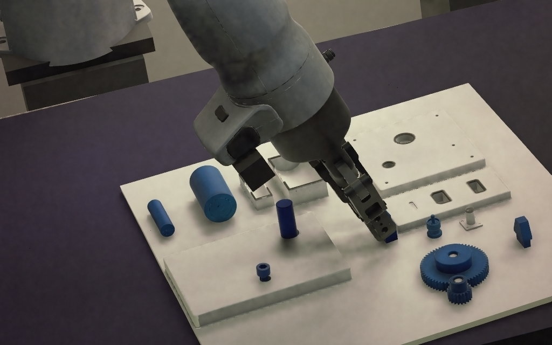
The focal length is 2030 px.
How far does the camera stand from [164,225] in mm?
1952

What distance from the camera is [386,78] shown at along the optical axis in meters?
2.170

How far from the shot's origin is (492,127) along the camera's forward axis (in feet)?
6.705

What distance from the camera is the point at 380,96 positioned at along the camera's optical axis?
214.0cm

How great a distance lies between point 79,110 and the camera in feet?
7.239

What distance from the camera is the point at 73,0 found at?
88.55 inches

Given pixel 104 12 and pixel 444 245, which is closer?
pixel 444 245

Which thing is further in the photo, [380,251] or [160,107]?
[160,107]

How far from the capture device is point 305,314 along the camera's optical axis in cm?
182.2

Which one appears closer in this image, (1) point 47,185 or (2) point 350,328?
(2) point 350,328

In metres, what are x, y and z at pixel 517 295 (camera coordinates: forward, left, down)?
(1.800, -0.214, 0.109)

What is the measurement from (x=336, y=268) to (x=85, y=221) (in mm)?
297

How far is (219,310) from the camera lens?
5.987 feet

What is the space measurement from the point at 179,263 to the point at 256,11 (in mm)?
304

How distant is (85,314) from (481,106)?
480mm

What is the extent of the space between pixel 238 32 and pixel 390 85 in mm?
484

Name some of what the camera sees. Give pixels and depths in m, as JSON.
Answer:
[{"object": "medium blue peg", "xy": [287, 209], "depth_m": 1.885}, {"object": "small blue block", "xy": [521, 223], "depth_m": 1.850}, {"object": "large blue cylinder", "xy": [215, 195], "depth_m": 1.950}, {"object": "small blue cylinder", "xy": [157, 211], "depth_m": 1.974}, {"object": "blue flanged cylinder", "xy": [435, 223], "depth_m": 1.890}]

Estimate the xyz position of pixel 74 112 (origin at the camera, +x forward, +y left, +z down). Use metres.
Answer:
(2.203, 0.220, -0.065)
